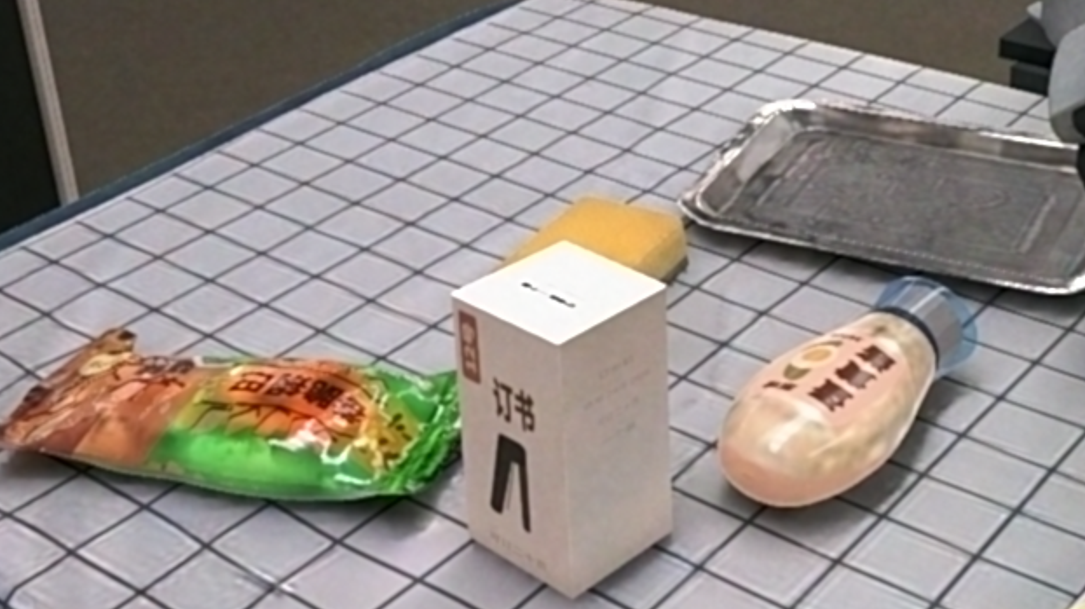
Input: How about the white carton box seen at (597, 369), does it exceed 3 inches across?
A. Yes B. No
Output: A.
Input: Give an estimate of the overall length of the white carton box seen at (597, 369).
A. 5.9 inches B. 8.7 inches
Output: A.
